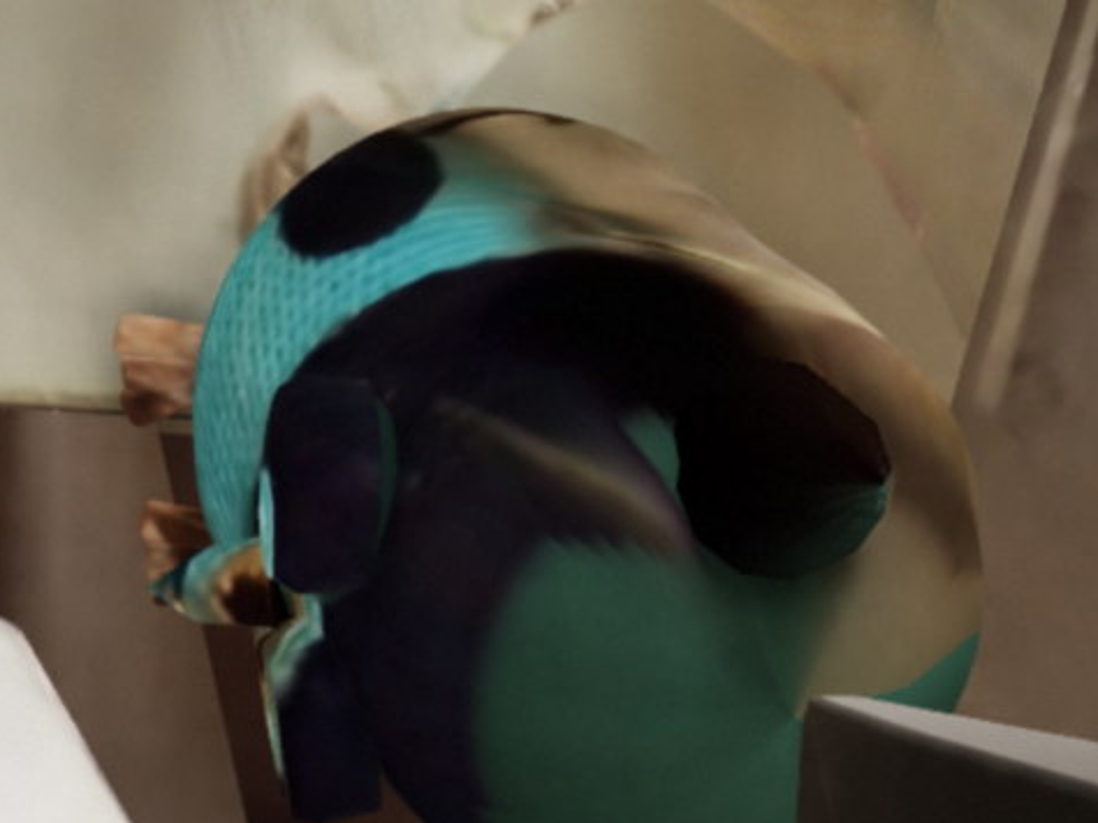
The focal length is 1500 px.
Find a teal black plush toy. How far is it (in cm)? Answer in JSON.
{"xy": [617, 420], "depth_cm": 18.9}
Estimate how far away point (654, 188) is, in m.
0.246
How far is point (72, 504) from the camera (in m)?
0.772
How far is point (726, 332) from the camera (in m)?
0.196
